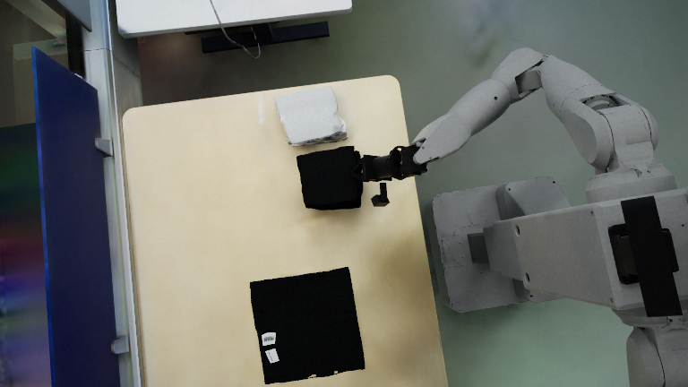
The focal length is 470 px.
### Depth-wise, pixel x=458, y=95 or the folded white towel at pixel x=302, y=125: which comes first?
folded white towel at pixel x=302, y=125

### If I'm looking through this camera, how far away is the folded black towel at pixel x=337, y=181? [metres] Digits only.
1.33

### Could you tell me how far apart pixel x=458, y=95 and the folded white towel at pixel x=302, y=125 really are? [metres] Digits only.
1.13

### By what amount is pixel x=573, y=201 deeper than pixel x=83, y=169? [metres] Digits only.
0.93

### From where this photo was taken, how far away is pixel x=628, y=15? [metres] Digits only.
2.33

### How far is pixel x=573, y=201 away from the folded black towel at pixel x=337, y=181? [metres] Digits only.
1.43

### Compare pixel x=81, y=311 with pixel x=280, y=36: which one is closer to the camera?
pixel x=81, y=311

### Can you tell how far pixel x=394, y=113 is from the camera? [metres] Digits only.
1.52

